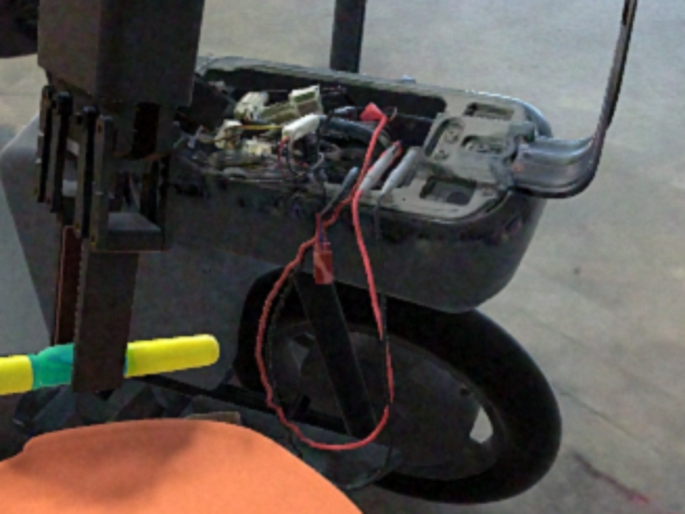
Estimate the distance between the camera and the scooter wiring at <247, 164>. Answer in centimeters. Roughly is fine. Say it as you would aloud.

seventy-five centimetres

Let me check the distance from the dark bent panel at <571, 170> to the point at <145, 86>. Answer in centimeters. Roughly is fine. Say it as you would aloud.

thirty-eight centimetres

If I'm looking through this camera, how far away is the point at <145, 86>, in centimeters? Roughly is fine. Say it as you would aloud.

forty centimetres

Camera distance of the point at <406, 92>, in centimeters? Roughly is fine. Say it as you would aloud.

seventy-nine centimetres

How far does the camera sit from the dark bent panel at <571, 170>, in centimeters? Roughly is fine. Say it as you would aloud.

sixty-eight centimetres

